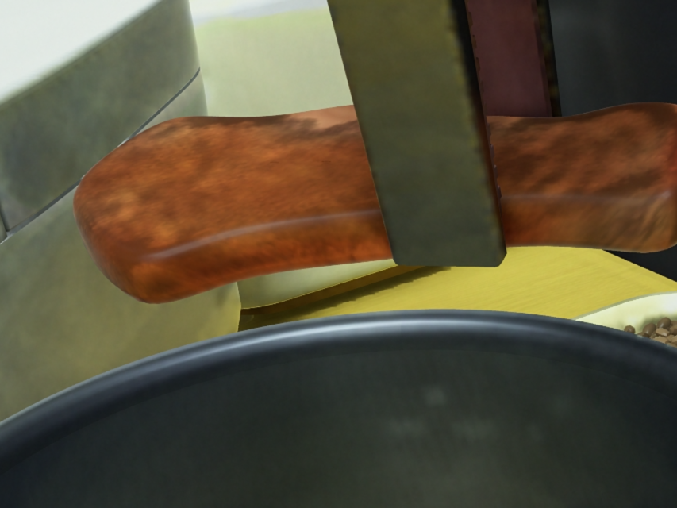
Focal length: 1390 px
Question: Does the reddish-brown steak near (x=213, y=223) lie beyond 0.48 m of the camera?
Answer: No.

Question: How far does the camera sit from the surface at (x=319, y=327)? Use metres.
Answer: 0.374 m.

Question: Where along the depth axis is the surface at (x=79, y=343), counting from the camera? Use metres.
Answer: 0.418 m.

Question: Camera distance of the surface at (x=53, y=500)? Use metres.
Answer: 0.351 m.

